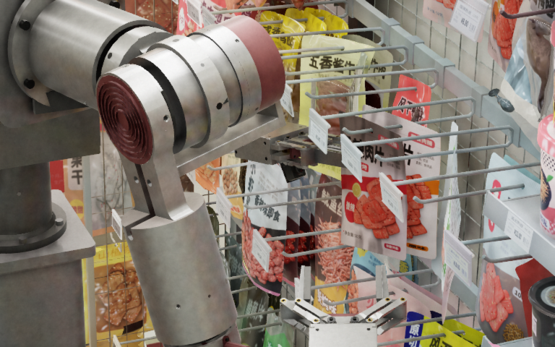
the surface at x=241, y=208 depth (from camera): 3.05 metres
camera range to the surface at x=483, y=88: 2.26 metres
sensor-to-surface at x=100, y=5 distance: 1.62 metres
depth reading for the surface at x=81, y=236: 1.99 metres
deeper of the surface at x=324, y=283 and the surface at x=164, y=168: The surface at x=324, y=283
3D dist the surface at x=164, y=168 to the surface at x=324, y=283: 1.33 metres
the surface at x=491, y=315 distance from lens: 2.14 metres
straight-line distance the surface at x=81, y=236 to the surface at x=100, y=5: 0.44 metres
